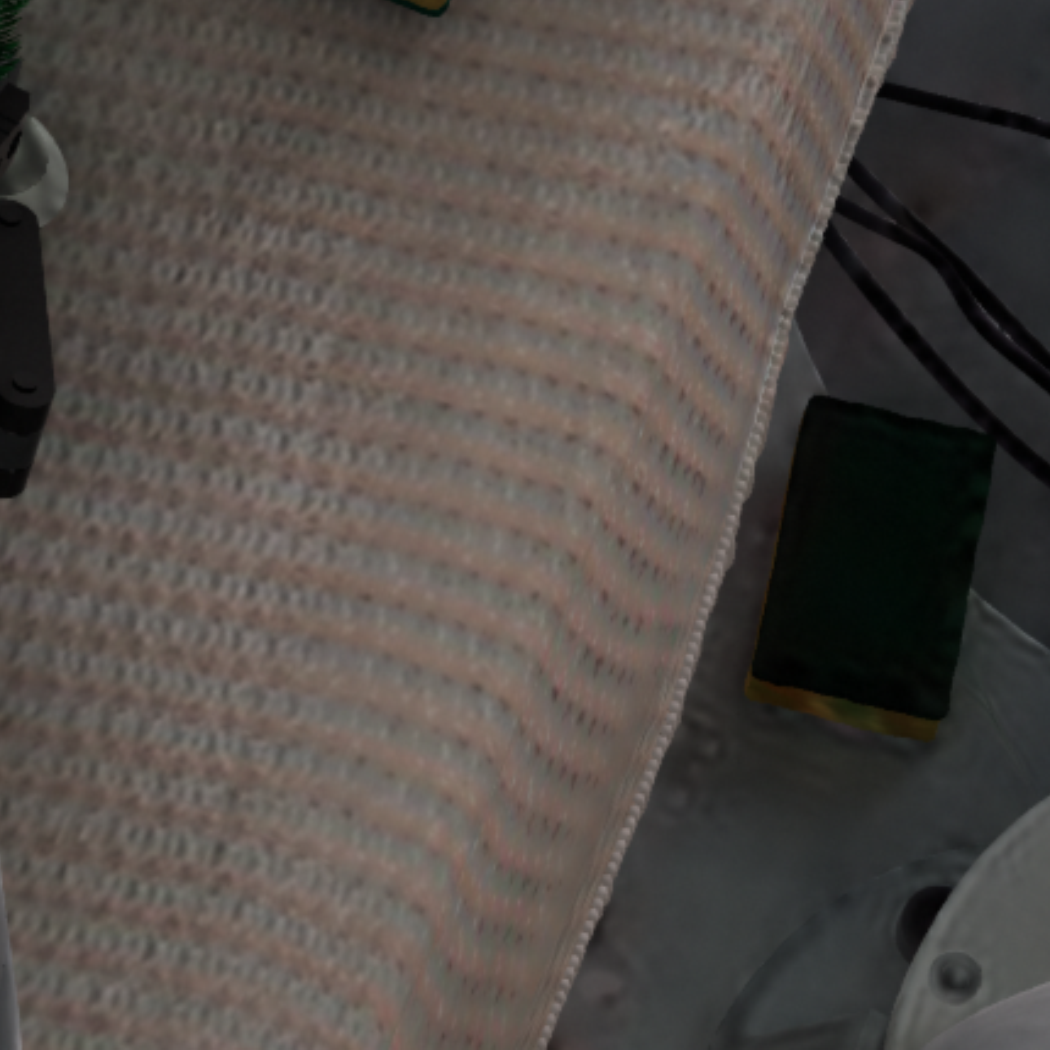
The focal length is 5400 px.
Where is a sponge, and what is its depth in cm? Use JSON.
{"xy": [885, 499], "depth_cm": 174.3}
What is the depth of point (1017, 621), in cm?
193.5
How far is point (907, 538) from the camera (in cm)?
173.9
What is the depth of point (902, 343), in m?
1.97
